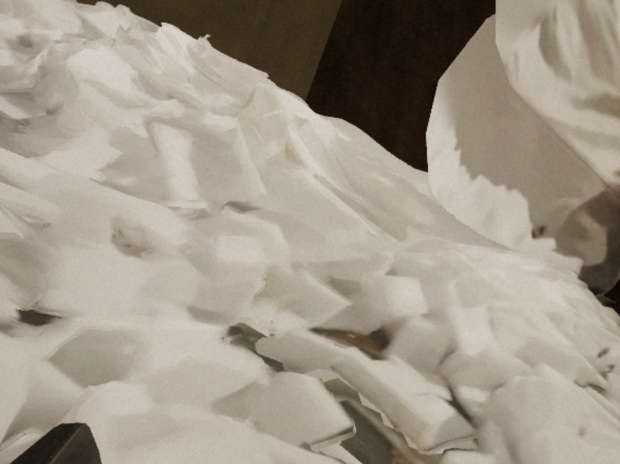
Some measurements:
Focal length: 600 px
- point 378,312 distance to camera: 1093 mm
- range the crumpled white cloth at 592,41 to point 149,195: 1016 mm
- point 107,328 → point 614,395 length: 1072 mm
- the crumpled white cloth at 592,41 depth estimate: 1317 mm
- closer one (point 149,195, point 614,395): point 149,195
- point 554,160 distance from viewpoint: 1864 mm
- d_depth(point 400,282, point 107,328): 452 mm
